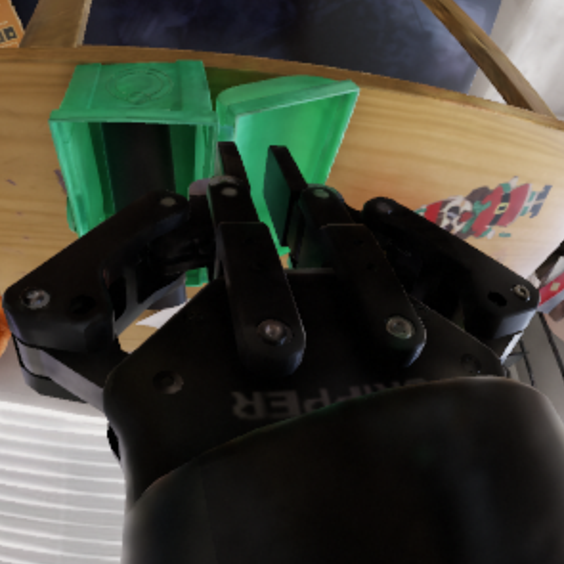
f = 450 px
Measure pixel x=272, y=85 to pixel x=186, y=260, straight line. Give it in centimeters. ~13.9 centimeters
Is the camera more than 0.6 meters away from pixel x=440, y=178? Nope
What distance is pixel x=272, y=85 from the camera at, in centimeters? ~22.0 centimeters
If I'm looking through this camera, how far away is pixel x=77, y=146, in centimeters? ~20.4 centimeters
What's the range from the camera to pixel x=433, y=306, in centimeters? ~13.1 centimeters
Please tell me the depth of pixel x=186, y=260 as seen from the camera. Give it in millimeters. ~124 millimeters
